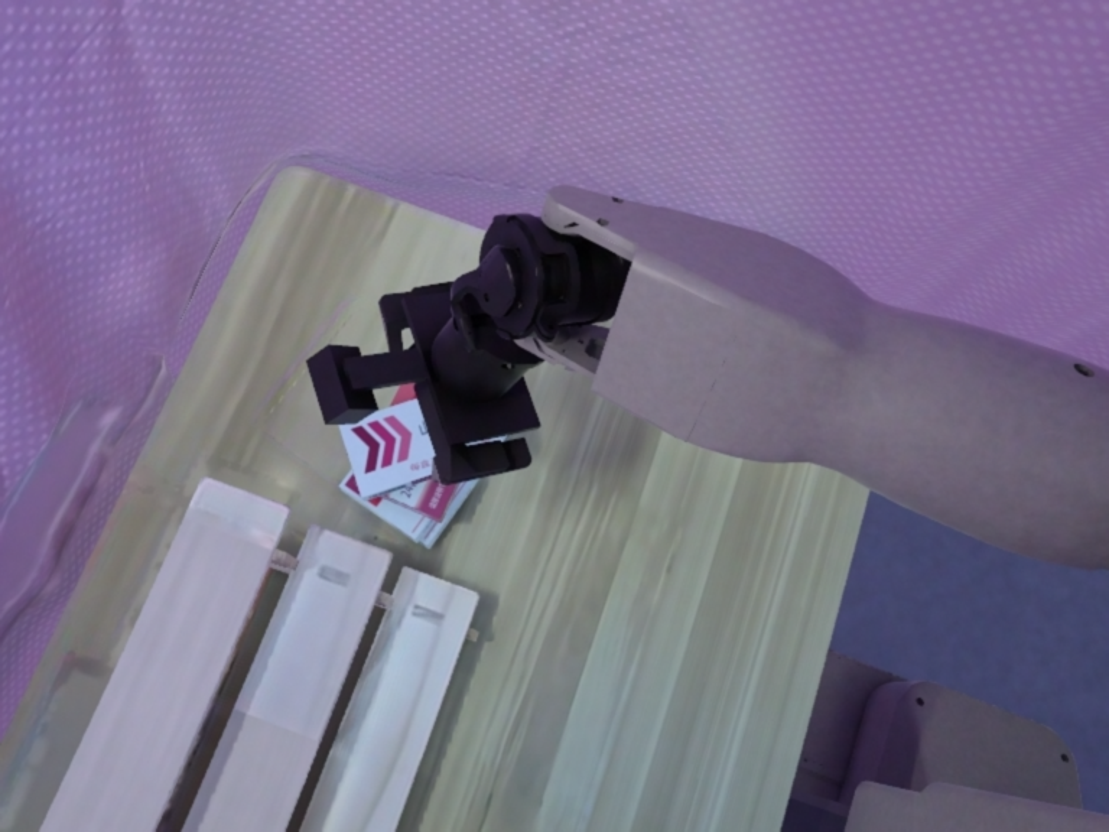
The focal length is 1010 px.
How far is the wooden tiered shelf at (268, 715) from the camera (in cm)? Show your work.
Real size ≈ 23.7 cm
Endpoints: (122, 650), (414, 781)
Size in the image = √((414 − 122)² + (781 − 650)²) = 320 px
Depth = focal length × real size ÷ size in the image = 1010 × 23.7 ÷ 320 = 74.8 cm
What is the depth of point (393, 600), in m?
0.78
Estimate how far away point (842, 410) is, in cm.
49.7
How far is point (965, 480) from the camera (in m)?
0.49
